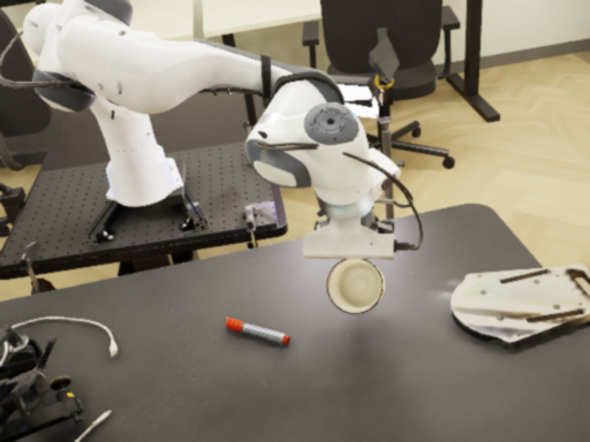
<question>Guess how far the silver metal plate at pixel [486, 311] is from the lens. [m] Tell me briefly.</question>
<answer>1.07 m from the camera.</answer>
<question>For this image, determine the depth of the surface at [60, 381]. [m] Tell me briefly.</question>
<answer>Somewhere near 1.02 m.</answer>
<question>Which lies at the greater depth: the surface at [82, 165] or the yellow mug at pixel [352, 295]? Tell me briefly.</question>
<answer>The surface at [82, 165] is the farther one.</answer>
